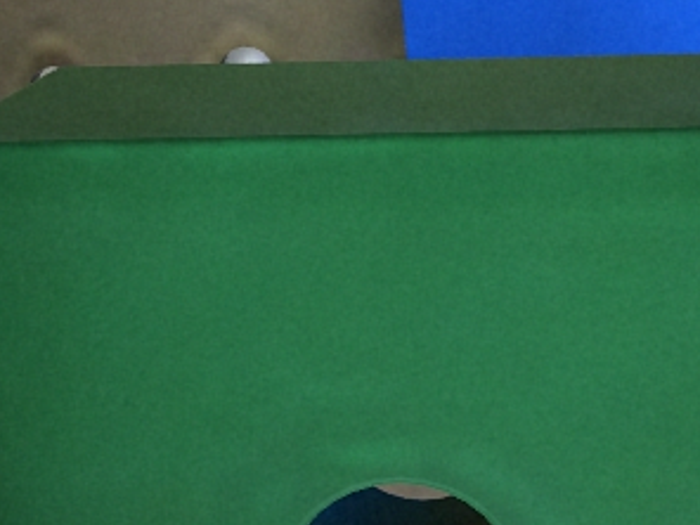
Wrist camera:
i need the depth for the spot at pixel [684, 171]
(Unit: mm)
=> I'd estimate 92 millimeters.
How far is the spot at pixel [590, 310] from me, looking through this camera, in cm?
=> Estimated at 9.5 centimeters.
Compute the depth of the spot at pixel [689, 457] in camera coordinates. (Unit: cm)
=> Roughly 9.7 centimeters.
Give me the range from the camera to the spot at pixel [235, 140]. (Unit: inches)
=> Its depth is about 3.7 inches.
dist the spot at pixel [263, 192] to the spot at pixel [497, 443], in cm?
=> That's roughly 2.2 centimeters.
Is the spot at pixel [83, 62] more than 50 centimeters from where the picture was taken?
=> No
